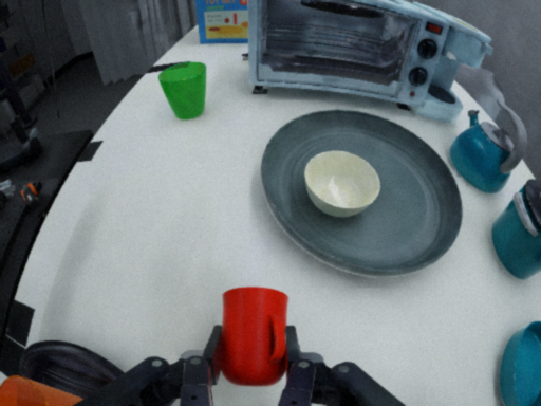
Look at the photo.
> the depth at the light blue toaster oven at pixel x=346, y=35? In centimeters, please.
31.9
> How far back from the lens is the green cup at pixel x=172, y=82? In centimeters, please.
31.9
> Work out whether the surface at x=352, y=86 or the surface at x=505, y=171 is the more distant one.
surface at x=352, y=86
